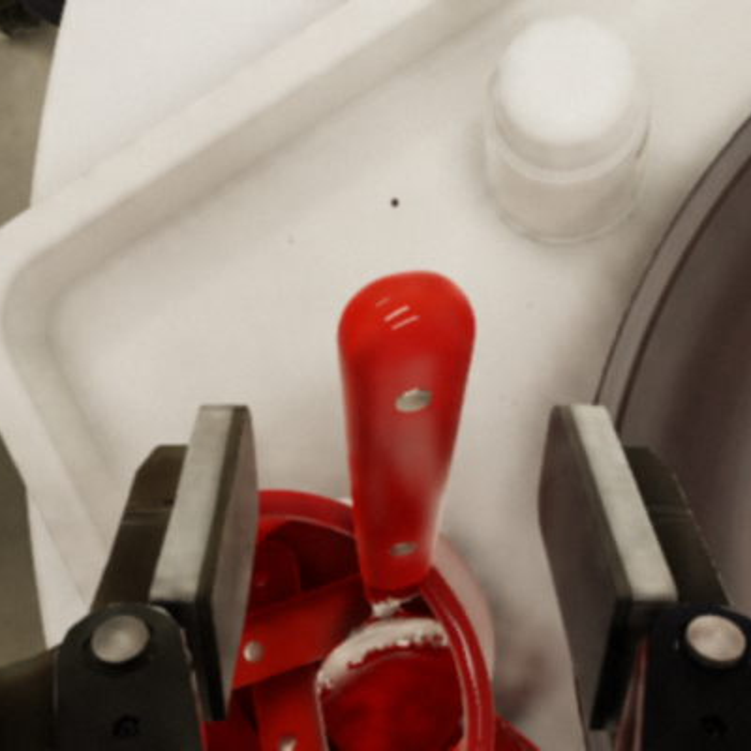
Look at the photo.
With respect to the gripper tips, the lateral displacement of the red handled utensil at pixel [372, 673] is 0.2 cm left.
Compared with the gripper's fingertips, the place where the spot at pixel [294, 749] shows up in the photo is lower.
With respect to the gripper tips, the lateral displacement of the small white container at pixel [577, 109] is 4.0 cm right.
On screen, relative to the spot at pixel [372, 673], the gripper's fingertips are higher.
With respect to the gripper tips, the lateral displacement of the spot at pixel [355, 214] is 0.7 cm left.
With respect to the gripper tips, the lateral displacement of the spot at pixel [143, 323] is 7.1 cm left.
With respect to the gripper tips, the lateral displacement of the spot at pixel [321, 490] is 1.6 cm left.
